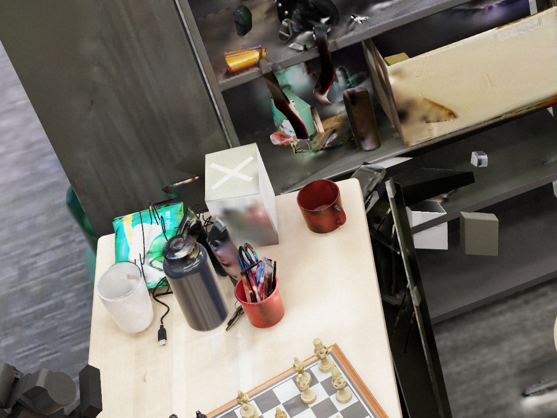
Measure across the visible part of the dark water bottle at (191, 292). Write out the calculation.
Actual size ≈ 9.0 cm
Endpoints: (176, 299), (218, 280)
Size in pixels = √((218 - 176)² + (299 - 280)²) = 46 px
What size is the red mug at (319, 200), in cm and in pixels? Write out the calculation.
Actual size ≈ 11.5 cm
Endpoints: (313, 180), (330, 232)
Size in pixels = √((330 - 313)² + (232 - 180)²) = 55 px
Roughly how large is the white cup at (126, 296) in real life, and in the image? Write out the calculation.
Actual size ≈ 14.4 cm
Endpoints: (110, 266), (145, 329)
Size in pixels = √((145 - 110)² + (329 - 266)²) = 72 px
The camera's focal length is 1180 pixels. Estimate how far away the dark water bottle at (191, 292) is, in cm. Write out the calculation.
Depth = focal length · actual size / size in pixels = 1180 · 9.0 / 46 = 230.9 cm
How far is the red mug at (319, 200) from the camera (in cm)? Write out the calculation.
Depth = focal length · actual size / size in pixels = 1180 · 11.5 / 55 = 246.7 cm
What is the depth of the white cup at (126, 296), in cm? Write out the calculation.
Depth = focal length · actual size / size in pixels = 1180 · 14.4 / 72 = 236.0 cm
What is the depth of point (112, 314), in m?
2.34
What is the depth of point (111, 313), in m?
2.34
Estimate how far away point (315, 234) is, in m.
2.48
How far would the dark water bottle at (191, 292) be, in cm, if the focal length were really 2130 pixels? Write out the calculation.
Depth = focal length · actual size / size in pixels = 2130 · 9.0 / 46 = 416.7 cm
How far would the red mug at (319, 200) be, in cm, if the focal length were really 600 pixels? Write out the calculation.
Depth = focal length · actual size / size in pixels = 600 · 11.5 / 55 = 125.5 cm
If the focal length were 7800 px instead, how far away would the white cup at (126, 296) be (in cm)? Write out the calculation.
Depth = focal length · actual size / size in pixels = 7800 · 14.4 / 72 = 1560.0 cm
